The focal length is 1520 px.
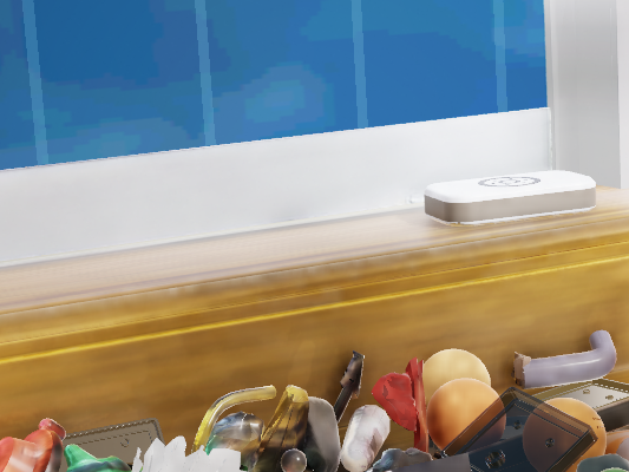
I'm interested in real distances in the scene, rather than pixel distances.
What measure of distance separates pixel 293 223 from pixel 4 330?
0.229 m

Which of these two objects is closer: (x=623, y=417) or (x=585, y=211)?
(x=623, y=417)

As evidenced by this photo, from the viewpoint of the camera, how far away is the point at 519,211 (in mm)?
847

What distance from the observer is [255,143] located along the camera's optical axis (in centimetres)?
88.3

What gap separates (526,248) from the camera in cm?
82.4

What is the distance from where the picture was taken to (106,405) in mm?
745

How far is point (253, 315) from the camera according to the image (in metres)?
0.767

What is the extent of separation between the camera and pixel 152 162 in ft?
2.815

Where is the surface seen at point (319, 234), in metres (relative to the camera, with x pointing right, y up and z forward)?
(0.003, 0.001, 0.850)

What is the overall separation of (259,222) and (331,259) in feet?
0.392

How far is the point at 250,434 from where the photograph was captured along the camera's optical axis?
70.1cm

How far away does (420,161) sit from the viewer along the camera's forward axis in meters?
0.930

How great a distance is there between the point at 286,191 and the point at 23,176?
0.157 m

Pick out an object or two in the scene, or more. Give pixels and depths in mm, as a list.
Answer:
- whitish rounded cylinder (359, 451): 723 mm

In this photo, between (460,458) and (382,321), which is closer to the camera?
(460,458)

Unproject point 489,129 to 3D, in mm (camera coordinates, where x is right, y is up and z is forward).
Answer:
(109, 67, 948)

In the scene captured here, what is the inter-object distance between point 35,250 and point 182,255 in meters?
0.085
